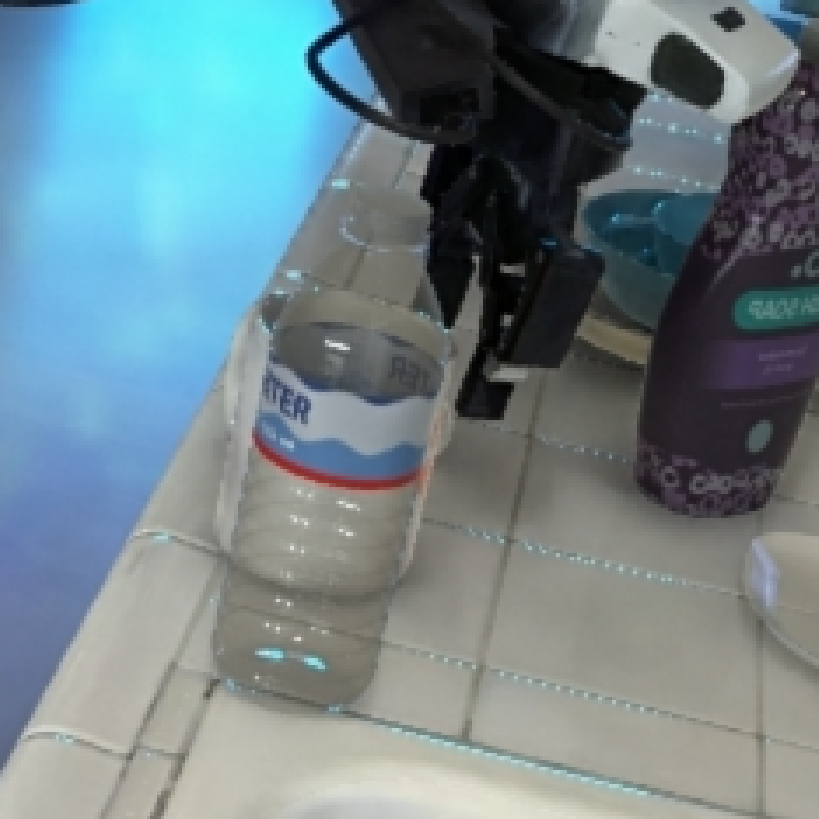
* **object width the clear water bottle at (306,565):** 0.062 metres
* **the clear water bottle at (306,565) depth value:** 0.834 metres
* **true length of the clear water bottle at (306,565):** 0.179 metres
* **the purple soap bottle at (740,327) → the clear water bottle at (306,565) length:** 0.292 metres
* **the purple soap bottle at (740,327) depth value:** 1.041 metres
